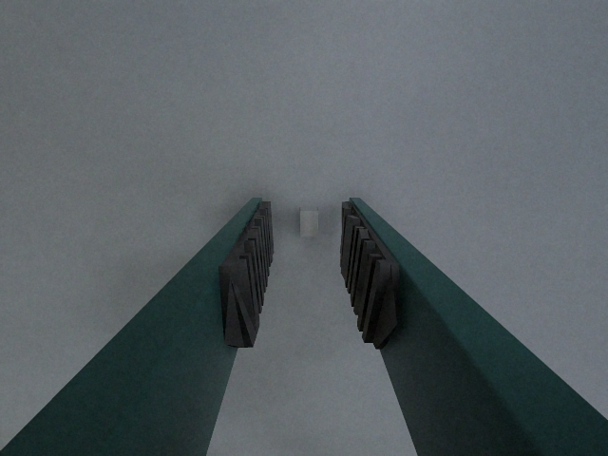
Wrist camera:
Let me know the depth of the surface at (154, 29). About 7.0 cm.
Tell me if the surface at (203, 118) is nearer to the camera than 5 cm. No.
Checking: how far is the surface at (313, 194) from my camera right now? About 9.5 cm.
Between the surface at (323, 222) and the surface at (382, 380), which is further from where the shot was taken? The surface at (382, 380).
